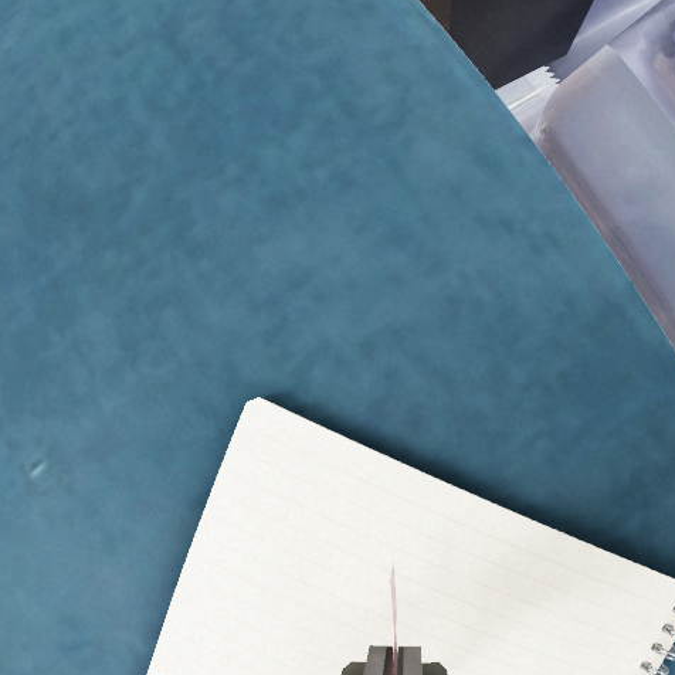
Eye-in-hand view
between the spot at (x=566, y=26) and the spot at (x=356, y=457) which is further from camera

The spot at (x=566, y=26)

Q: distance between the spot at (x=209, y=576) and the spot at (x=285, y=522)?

Approx. 3.7 cm

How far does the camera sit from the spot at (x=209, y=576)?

Approx. 21.8 cm

